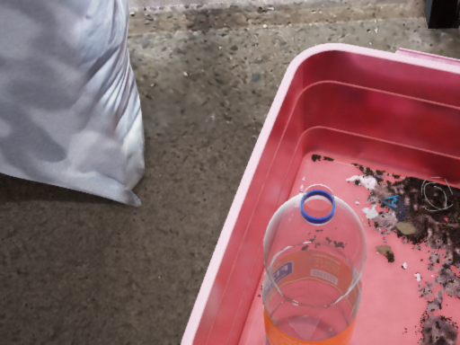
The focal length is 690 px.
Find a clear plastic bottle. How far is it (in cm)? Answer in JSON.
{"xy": [321, 309], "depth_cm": 67.4}
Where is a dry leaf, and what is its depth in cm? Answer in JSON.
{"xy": [402, 227], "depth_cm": 96.2}
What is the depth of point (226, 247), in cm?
74.5
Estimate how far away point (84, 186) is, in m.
1.007
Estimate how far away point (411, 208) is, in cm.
97.2
